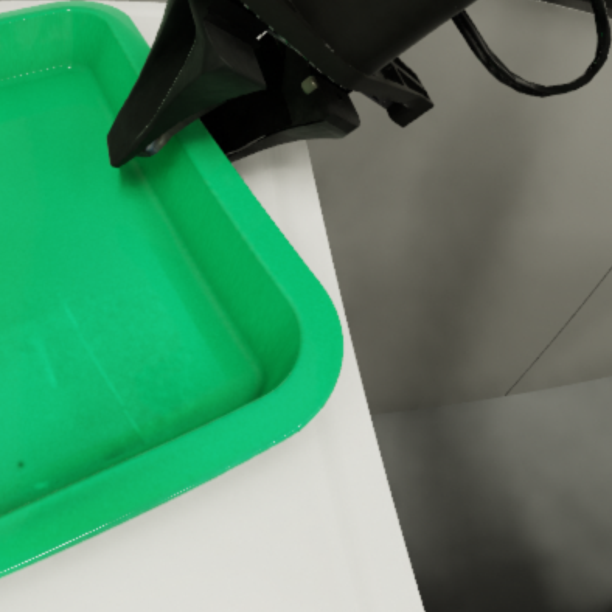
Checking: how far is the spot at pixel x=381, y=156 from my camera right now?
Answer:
50.7 centimetres
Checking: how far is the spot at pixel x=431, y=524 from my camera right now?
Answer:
90.5 centimetres
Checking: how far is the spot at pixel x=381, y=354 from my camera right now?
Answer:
82.6 centimetres
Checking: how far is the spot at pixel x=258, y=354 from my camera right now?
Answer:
18.6 centimetres
